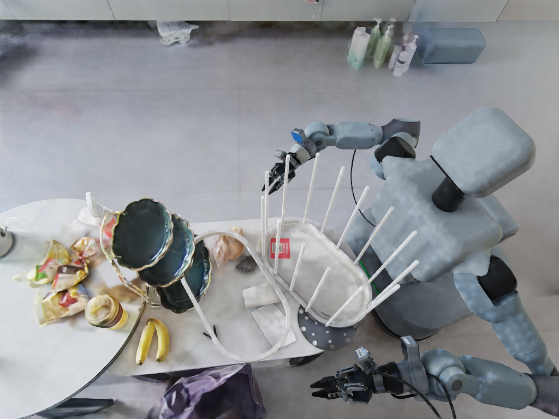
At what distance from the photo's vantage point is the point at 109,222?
1049mm

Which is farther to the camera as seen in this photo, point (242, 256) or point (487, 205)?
point (487, 205)

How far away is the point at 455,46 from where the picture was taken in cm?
231.3

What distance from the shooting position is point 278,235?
34.42 inches

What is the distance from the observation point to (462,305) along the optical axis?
1.29 meters

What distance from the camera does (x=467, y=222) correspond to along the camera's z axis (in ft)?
2.79

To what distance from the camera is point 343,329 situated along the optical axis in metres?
1.09

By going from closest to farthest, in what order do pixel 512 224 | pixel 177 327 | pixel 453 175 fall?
1. pixel 453 175
2. pixel 177 327
3. pixel 512 224

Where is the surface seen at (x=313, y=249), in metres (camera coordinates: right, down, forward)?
(0.125, 0.145, 1.225)

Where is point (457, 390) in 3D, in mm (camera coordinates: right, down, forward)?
(388, 395, 728)

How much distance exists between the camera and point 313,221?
4.224 ft

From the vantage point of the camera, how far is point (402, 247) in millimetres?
880

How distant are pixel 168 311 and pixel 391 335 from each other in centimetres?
91.3

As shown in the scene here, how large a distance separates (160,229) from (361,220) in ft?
2.92

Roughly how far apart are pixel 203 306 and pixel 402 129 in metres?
0.96

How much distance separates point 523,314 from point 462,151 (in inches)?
18.04

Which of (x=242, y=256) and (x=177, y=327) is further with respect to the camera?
(x=242, y=256)
